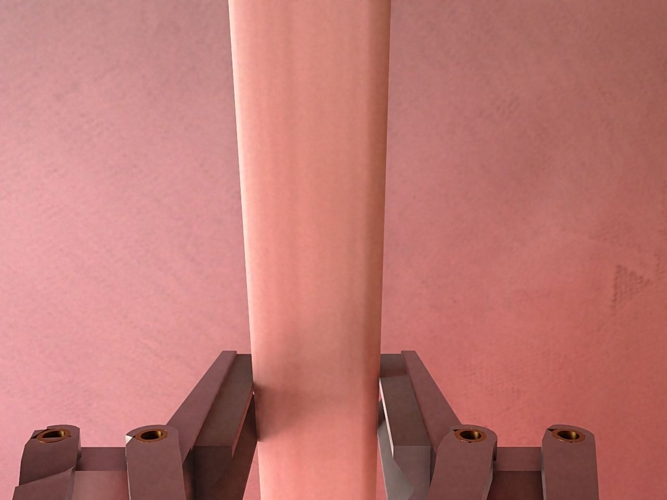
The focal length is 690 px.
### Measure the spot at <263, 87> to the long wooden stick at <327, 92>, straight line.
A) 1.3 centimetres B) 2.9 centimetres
A

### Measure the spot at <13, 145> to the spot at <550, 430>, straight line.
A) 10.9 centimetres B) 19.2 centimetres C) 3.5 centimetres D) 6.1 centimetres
B

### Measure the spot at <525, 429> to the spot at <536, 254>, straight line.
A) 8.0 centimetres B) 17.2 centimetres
A

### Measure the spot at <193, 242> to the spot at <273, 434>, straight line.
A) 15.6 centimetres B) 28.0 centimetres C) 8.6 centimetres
C

